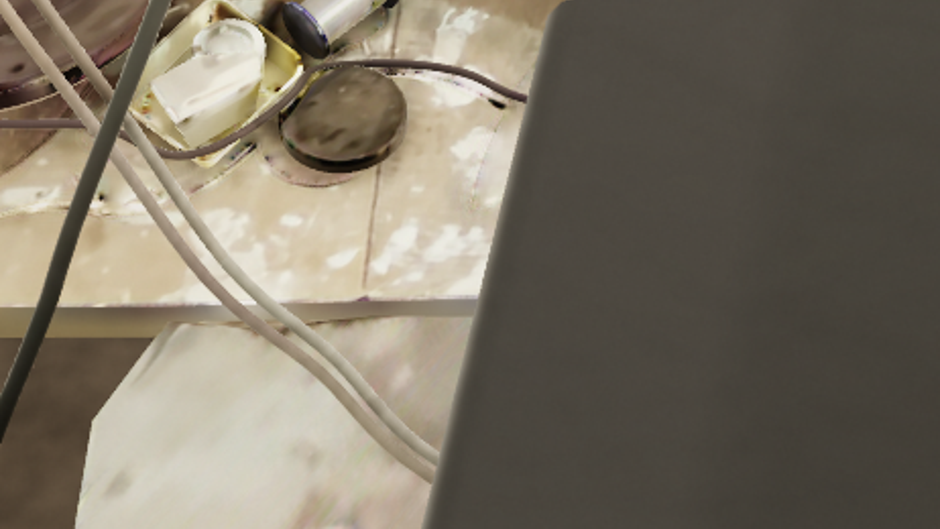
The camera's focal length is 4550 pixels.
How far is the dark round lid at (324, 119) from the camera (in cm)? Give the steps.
Real size ≈ 5.3 cm
Edges: (279, 119), (408, 119)
Apparent size = 408 − 279 = 129 px
Depth = focal length × real size / apparent size = 4550 × 5.3 / 129 = 186.9 cm
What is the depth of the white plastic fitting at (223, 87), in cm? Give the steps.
Real size ≈ 3.8 cm
Edges: (193, 42), (244, 118)
Apparent size = √((244 − 193)² + (118 − 42)²) = 92 px
Depth = focal length × real size / apparent size = 4550 × 3.8 / 92 = 187.9 cm
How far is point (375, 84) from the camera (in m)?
1.86
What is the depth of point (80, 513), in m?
1.53
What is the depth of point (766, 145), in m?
1.23
